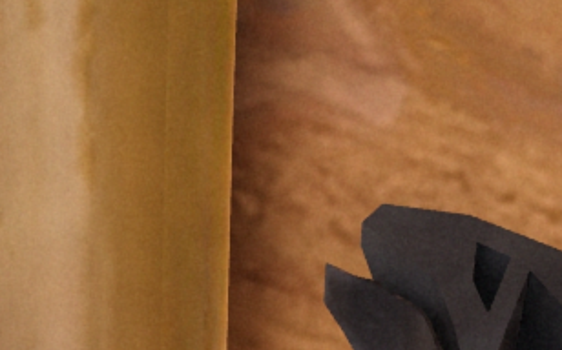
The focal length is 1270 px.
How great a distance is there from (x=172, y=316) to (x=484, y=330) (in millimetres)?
51

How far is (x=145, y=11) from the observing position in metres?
0.147

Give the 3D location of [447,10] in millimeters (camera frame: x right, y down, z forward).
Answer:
(25, -25, 200)

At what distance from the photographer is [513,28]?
0.201 meters

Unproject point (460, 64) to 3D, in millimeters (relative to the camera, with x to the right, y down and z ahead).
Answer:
(28, -17, 201)

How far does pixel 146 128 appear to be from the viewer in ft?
0.489

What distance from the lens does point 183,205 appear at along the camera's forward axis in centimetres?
15.4

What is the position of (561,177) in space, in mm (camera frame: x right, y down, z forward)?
(44, 1, 204)

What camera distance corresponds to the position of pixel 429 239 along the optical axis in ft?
0.443

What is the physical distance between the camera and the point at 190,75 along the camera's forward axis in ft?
0.501

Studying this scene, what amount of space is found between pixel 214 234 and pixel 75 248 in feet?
0.067

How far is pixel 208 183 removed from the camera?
158mm

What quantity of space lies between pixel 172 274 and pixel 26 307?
0.018 m

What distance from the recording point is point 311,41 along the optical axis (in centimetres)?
19.8

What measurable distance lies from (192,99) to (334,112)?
50 millimetres

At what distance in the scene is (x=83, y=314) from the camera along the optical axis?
149 millimetres
